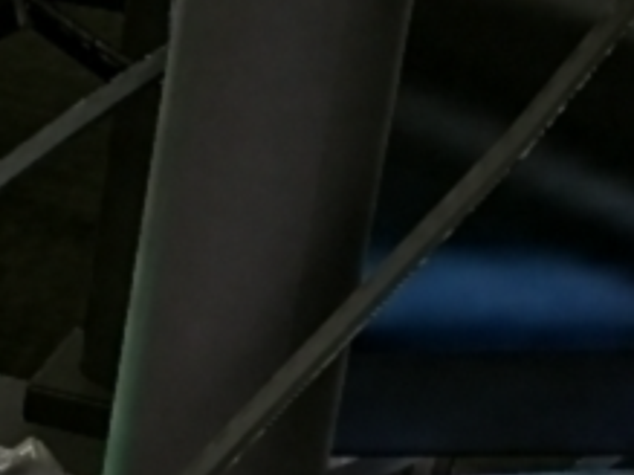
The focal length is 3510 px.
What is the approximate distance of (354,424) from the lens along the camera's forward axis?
67.5cm

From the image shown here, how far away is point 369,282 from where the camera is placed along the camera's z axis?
1.498ft

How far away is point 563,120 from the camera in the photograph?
2.240 ft

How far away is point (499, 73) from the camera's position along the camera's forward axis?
2.218 ft

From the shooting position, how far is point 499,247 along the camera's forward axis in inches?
26.78

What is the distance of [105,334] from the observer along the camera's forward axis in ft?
3.19

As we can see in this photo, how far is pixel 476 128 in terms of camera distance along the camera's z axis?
0.68 meters

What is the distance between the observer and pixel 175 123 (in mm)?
463

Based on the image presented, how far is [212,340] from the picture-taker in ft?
1.53
